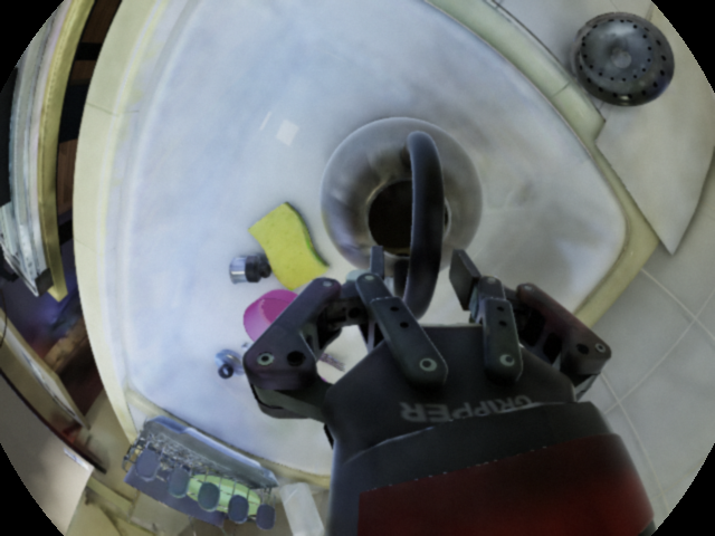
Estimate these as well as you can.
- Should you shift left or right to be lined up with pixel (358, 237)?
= left
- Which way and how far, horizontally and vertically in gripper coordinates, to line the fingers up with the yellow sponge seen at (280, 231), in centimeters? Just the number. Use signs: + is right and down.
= [-15.1, 5.2]
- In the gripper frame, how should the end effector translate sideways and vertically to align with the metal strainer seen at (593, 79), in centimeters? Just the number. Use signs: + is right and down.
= [13.6, -14.4]
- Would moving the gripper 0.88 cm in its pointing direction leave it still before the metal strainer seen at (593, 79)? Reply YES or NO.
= YES.
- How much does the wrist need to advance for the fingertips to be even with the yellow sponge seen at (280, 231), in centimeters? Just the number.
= 18.8
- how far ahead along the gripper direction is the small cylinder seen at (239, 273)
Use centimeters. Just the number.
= 17.4
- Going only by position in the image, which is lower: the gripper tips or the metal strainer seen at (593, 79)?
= The gripper tips.
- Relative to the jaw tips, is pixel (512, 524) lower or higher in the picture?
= Lower.
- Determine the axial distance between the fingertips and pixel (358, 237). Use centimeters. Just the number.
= 8.4
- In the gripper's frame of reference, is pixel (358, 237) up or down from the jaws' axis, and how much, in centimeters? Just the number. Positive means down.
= 1.8
